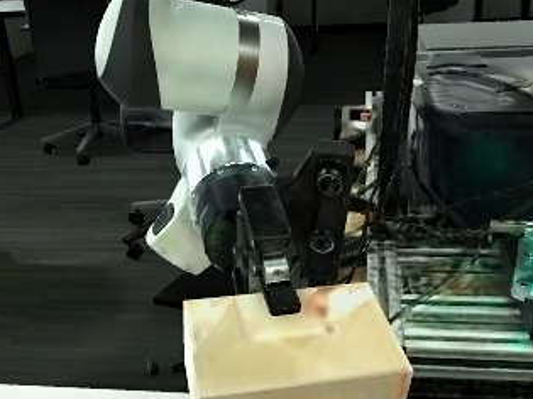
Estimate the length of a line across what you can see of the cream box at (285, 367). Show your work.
True size ≈ 14.0 cm
Edge pixels: (187, 380), (404, 352)
Size in the image = sqrt((404 - 187)^2 + (380 - 352)^2) = 219 px
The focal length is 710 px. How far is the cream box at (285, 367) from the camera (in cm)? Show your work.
Distance from the camera = focal length * true size / size in the image = 710 * 14.0 / 219 = 45.4 cm
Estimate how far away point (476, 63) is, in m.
1.10
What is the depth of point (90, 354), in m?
2.17
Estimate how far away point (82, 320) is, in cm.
236.1
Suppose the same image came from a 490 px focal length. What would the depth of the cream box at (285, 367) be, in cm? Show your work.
Distance from the camera = focal length * true size / size in the image = 490 * 14.0 / 219 = 31.3 cm
